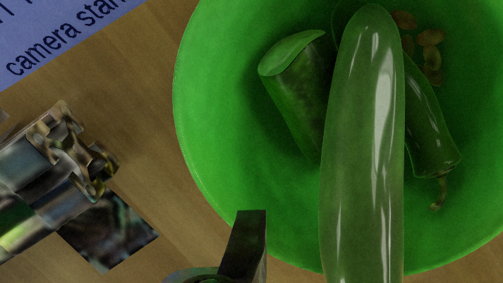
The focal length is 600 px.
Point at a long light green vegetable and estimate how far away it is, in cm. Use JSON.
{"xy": [348, 260], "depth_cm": 24.4}
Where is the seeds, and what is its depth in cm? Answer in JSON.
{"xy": [428, 68], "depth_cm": 29.5}
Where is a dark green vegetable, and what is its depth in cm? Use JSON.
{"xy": [429, 157], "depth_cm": 27.5}
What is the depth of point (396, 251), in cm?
25.0
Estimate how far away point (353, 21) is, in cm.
24.3
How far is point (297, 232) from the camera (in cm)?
28.6
